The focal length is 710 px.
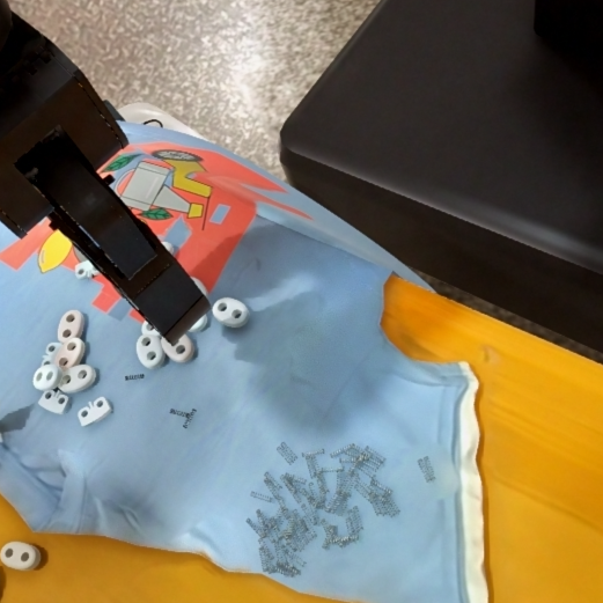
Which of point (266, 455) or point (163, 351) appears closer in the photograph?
point (266, 455)

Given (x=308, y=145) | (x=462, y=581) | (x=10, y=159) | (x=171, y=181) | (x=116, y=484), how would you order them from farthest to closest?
(x=308, y=145)
(x=171, y=181)
(x=116, y=484)
(x=462, y=581)
(x=10, y=159)

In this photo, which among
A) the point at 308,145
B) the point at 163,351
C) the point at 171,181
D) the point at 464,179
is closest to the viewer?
the point at 163,351

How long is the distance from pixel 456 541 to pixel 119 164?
32.4 centimetres

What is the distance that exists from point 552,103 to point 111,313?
560 mm

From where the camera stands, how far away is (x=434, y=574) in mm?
312

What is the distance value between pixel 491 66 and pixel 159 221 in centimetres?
52.3

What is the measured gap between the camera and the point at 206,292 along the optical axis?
41.0cm

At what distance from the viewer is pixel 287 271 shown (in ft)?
1.340

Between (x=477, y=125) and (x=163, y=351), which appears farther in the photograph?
(x=477, y=125)

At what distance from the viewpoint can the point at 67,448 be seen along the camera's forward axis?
0.387 metres

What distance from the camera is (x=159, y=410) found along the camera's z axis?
0.385m

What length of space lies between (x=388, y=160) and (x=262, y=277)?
423mm

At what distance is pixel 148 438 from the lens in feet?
1.242

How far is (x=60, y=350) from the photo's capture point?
16.33 inches

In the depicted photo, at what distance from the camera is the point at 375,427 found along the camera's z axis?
351mm

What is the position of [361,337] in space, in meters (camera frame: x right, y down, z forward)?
(0.032, 0.019, 0.376)

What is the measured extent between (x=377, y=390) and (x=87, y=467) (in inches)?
6.36

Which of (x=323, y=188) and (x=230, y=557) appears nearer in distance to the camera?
(x=230, y=557)

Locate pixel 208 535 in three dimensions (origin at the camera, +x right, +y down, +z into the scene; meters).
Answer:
(-0.045, 0.114, 0.344)

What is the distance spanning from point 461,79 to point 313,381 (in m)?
0.565

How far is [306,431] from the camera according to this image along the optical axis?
1.177 ft

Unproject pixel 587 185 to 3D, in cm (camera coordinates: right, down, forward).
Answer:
(28.1, -11.4, 71.6)
